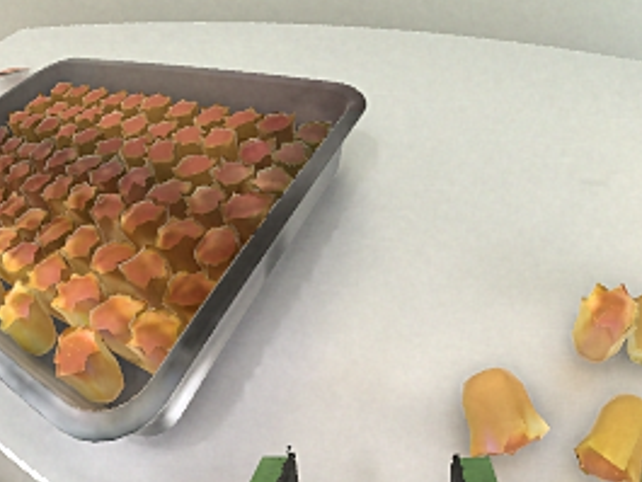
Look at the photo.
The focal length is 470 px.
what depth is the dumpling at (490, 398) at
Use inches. 7.4 inches
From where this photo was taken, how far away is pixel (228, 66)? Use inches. 20.2 inches
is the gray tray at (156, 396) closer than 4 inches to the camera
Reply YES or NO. NO
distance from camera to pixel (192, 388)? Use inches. 8.8 inches
